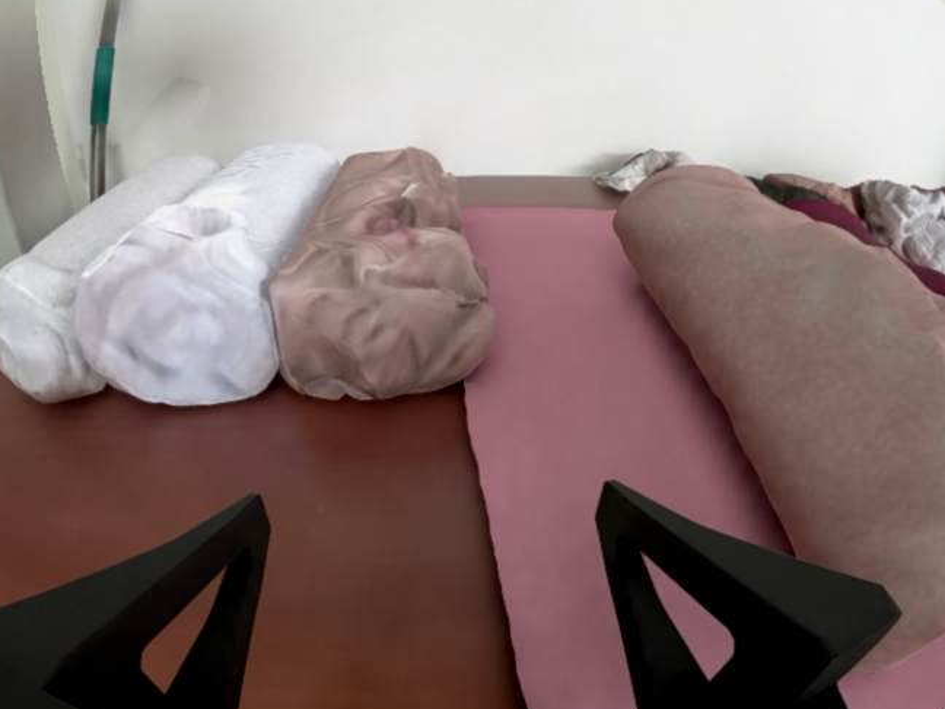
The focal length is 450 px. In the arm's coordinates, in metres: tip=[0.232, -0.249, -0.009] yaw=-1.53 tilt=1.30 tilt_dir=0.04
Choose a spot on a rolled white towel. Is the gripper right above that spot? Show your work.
Rolled white towel: pixel (199, 326)
Where the gripper would land: (431, 607)
Offset right in the image ≈ -0.122 m
Offset up in the image ≈ 0.118 m
Image right, in the arm's axes = (cos(yaw), sin(yaw)) = (cos(-1.53), sin(-1.53)) = (0.041, -0.999)
Image up, in the arm's axes = (-sin(yaw), cos(yaw)) = (0.999, 0.041)
Move = offset right × image right + offset up × image up = -0.122 × (0.041, -0.999) + 0.118 × (0.999, 0.041) = (0.113, 0.127) m
Target = tip + move = (0.232, -0.249) + (0.113, 0.127) = (0.345, -0.122) m
Length of the move = √(0.113² + 0.127²) = 0.170 m
Lined up (within 0.02 m)? 0.170 ≥ 0.02, so no
